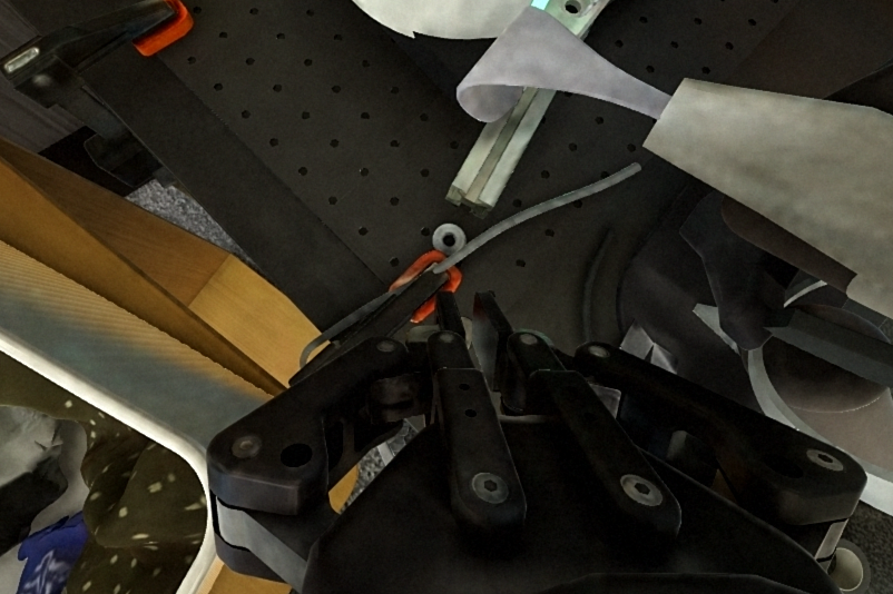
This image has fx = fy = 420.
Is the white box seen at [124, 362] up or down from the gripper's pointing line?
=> Down.
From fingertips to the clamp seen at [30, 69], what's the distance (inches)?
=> 10.0 in.
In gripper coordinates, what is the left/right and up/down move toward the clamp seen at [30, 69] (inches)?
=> Left by 8.6 in / up by 4.0 in.
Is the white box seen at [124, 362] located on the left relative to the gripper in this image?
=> Yep.
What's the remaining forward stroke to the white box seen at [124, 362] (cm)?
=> 1.6 cm.
